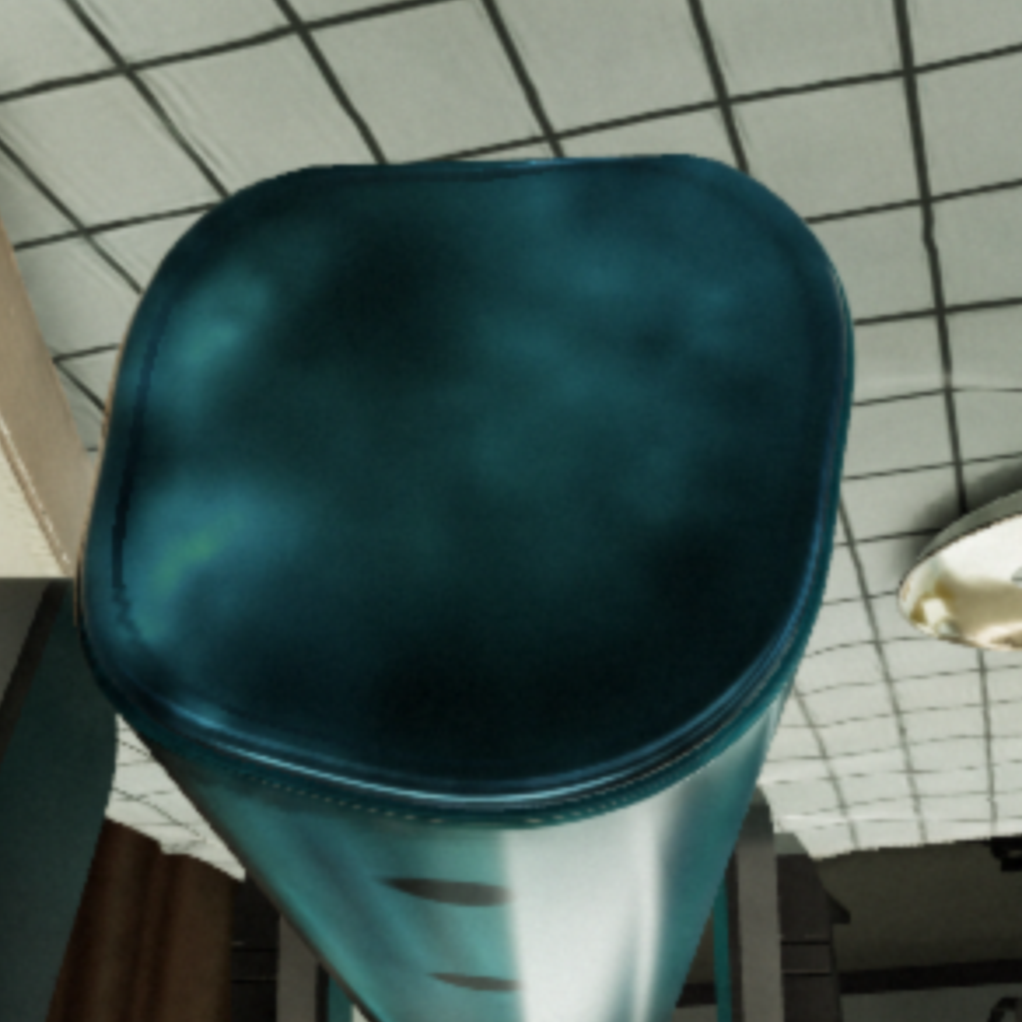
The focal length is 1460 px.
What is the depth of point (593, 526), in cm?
9.2
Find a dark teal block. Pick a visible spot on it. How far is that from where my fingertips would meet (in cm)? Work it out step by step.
Where the fingertips would meet: at (603, 622), depth: about 11.9 cm
Dark teal block: at (596, 596), depth: about 8.9 cm
Ahead = object depth - fingertip depth = 8.9 - 11.9 = -3.0 cm
Right of the fingertips: about -0.2 cm
Down from the fingertips: about -0.8 cm
Total distance = sqrt(ahead^2 + right^2 + down^2) = sqrt((-3.0)^2 + (-0.2)^2 + (-0.8)^2) = 3.1 cm
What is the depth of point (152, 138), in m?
0.313
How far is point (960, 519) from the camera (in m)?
0.461
